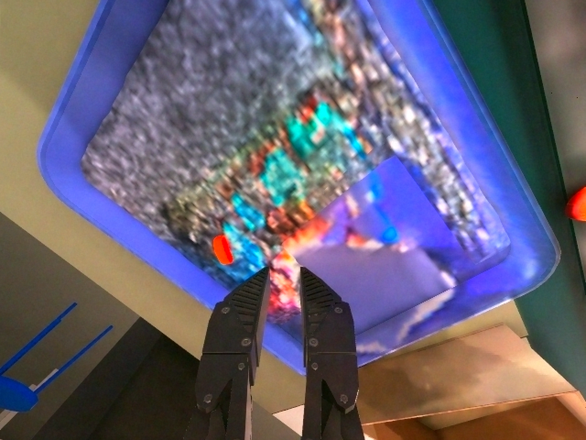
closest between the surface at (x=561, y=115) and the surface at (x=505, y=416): The surface at (x=561, y=115).
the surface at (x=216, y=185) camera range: 20 cm.
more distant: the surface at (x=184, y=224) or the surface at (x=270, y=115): The surface at (x=184, y=224).
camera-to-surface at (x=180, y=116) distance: 18 cm.
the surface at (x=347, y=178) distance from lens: 19 cm.
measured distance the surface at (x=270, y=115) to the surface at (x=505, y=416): 57 cm.
